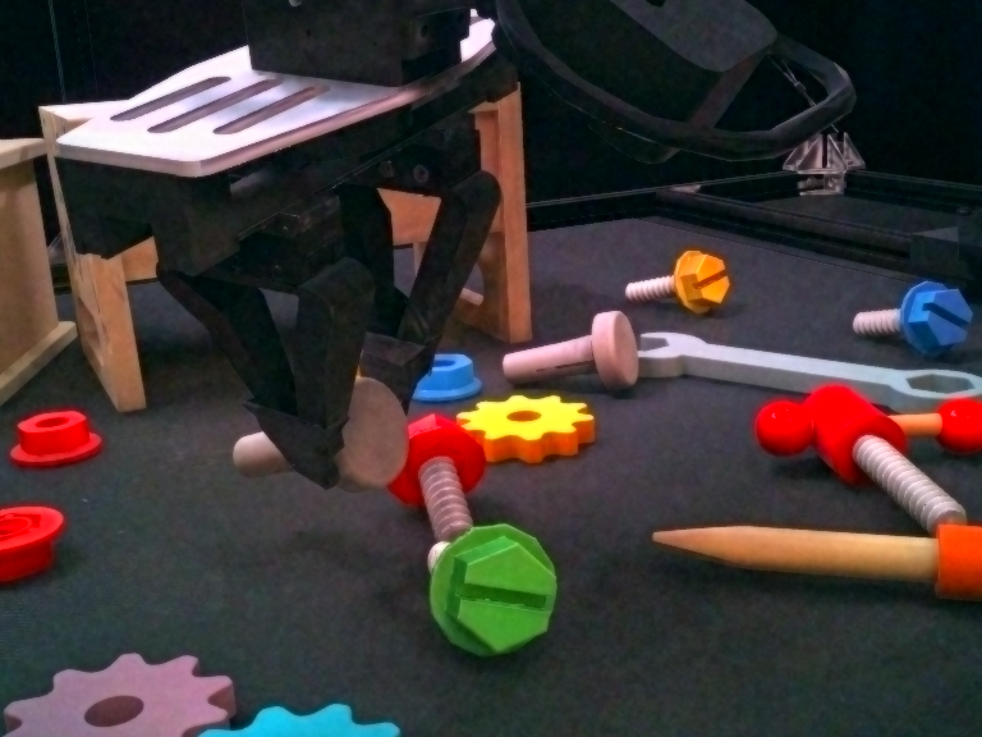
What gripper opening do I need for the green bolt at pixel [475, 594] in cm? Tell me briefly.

Somewhere near 3.2 centimeters.

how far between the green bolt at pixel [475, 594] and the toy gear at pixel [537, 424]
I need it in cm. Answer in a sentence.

It's about 16.0 centimeters.

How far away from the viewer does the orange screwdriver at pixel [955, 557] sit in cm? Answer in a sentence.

It's about 31.8 centimeters away.

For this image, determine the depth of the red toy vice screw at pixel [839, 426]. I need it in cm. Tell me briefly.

About 40.2 centimeters from the camera.

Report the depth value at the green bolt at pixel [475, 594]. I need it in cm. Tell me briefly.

Approximately 30.3 centimeters.

